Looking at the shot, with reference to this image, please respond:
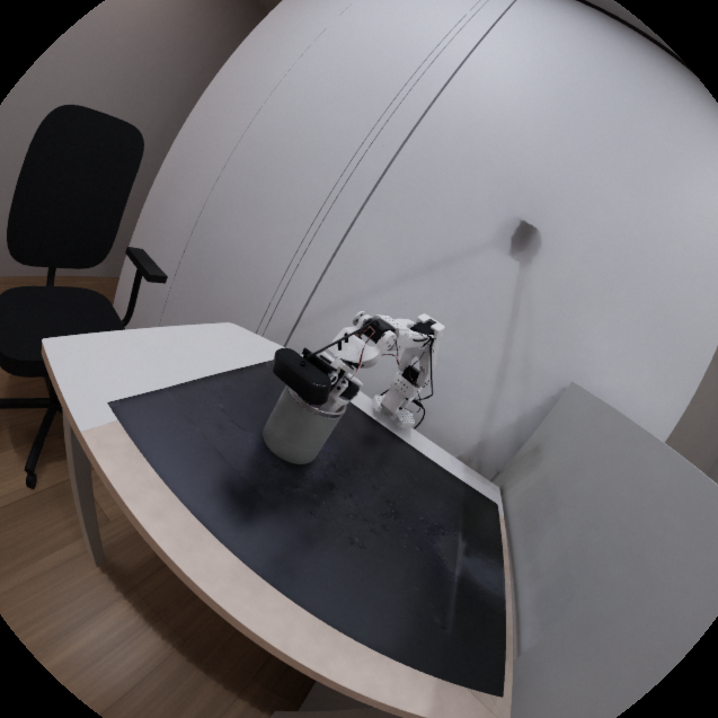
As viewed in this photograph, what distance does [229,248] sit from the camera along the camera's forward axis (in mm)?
940

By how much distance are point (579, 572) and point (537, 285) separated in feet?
2.075

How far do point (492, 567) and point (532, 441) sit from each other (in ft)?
1.274

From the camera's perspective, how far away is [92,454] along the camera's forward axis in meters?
0.220

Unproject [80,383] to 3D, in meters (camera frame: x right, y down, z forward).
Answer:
(-0.355, 0.031, 0.271)

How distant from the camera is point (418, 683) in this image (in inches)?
6.80

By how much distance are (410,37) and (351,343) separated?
3.715 feet

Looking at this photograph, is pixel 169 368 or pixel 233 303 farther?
pixel 233 303

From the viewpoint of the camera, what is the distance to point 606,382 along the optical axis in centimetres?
61.5

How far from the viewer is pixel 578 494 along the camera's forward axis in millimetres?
374

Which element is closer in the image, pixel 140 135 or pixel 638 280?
pixel 638 280

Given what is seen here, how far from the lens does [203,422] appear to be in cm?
36.9

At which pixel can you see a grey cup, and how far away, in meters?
(286, 435), 0.384 meters

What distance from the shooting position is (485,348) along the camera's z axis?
0.721 meters

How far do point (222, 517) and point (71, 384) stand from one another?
0.256m

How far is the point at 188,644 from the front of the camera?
1.568 ft

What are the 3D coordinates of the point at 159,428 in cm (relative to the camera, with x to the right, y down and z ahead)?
(-24.5, 8.6, 31.0)

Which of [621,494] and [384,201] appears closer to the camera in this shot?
[621,494]
